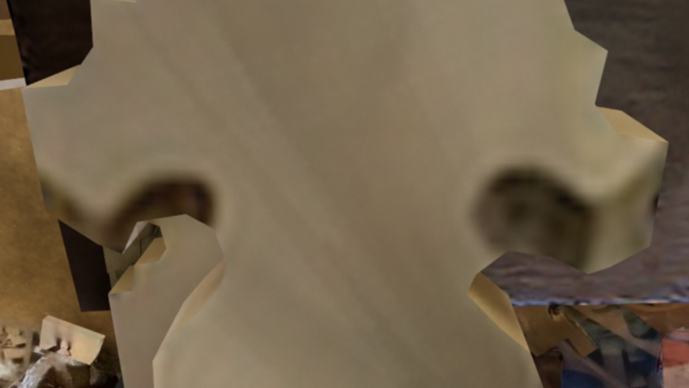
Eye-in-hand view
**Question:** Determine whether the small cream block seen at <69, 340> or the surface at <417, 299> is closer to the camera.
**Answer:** the surface at <417, 299>

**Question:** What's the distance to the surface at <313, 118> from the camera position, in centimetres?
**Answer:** ~6.5 cm

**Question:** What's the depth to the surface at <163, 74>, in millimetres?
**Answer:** ~64 mm

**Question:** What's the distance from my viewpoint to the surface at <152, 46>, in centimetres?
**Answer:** ~6.3 cm

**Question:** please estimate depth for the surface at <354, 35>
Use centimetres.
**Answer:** ~6.1 cm

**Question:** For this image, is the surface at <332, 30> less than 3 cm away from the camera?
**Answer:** no

